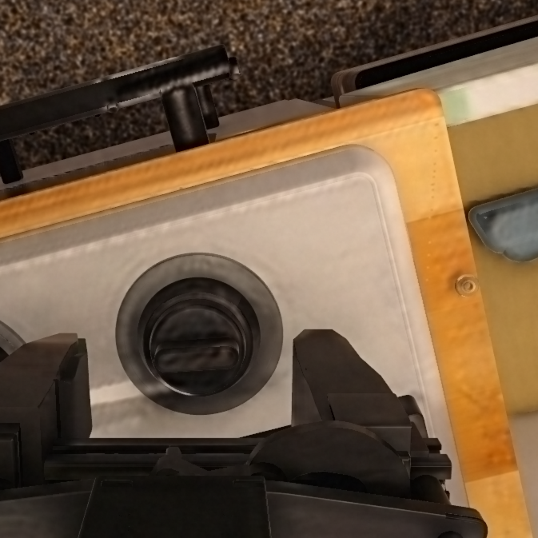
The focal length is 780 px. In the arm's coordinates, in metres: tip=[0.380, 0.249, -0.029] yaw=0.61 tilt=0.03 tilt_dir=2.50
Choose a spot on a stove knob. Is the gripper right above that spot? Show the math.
Stove knob: at (206, 316)
Going straight down, the gripper lands at: (193, 360)
Offset right in the image: about 0.003 m
Offset up in the image: about 0.010 m
Image right, in the arm's axes = (cos(yaw), sin(yaw)) = (cos(0.61), sin(0.61)) = (0.820, 0.573)
Image up, in the arm's axes = (-sin(yaw), cos(yaw)) = (-0.573, 0.820)
Move = offset right * image right + offset up * image up = 0.003 * (0.820, 0.573) + 0.010 * (-0.573, 0.820) = (-0.003, 0.010) m
Target = tip + move = (0.380, 0.249) + (-0.003, 0.010) = (0.377, 0.259) m
Length of the move = sqrt((-0.003)^2 + 0.010^2) = 0.010 m
Lined up (within 0.02 m)? 0.010 < 0.02, so yes
